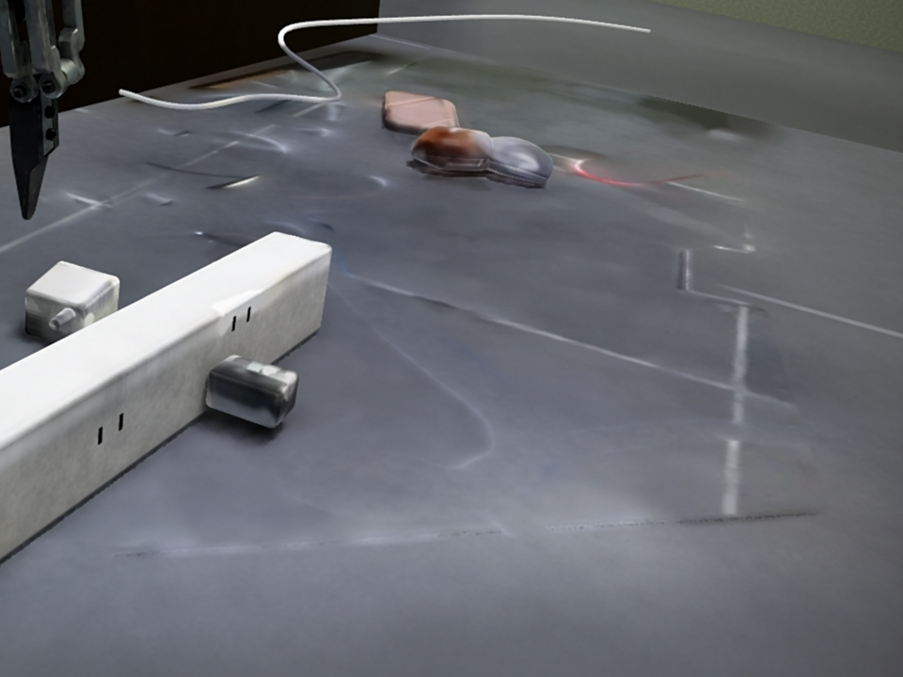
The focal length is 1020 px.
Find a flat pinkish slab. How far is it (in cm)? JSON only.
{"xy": [402, 103], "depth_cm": 101.0}
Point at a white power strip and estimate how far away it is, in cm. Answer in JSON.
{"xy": [217, 339], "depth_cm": 45.3}
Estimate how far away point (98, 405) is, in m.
0.383
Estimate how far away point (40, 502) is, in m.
0.370
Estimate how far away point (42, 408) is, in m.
0.359
